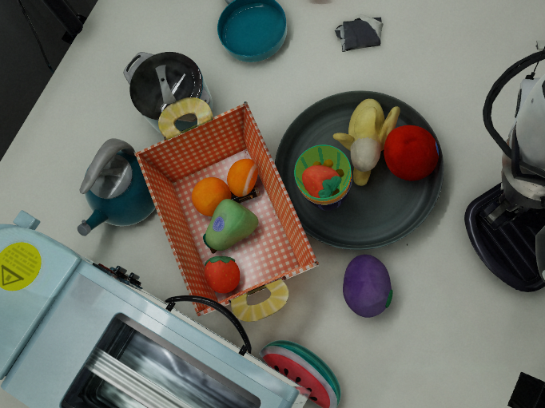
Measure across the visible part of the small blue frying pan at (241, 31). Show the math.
True size ≈ 11.7 cm
Edges: (217, 31), (286, 31)
Size in the image = 286 - 217 = 69 px
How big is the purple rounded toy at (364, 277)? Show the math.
True size ≈ 8.8 cm
Edges: (359, 255), (373, 316)
Size in the image = √((373 - 359)² + (316 - 255)²) = 63 px
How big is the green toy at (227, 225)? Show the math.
True size ≈ 8.2 cm
Edges: (206, 246), (246, 207)
Size in the image = √((246 - 206)² + (246 - 207)²) = 56 px
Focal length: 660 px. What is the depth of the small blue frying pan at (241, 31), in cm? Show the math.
Distance = focal length × true size / size in the image = 660 × 11.7 / 69 = 111.9 cm
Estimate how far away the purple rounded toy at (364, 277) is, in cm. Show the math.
Distance = focal length × true size / size in the image = 660 × 8.8 / 63 = 92.2 cm
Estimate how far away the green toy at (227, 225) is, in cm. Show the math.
Distance = focal length × true size / size in the image = 660 × 8.2 / 56 = 96.6 cm
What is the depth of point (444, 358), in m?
0.933
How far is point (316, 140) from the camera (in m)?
1.029
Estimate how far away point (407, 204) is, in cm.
98.6
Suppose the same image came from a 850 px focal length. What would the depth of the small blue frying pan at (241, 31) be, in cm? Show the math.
Distance = focal length × true size / size in the image = 850 × 11.7 / 69 = 144.1 cm
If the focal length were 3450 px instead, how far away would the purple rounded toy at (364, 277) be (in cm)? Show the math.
Distance = focal length × true size / size in the image = 3450 × 8.8 / 63 = 481.9 cm
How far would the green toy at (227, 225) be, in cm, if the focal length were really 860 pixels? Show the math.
Distance = focal length × true size / size in the image = 860 × 8.2 / 56 = 125.9 cm
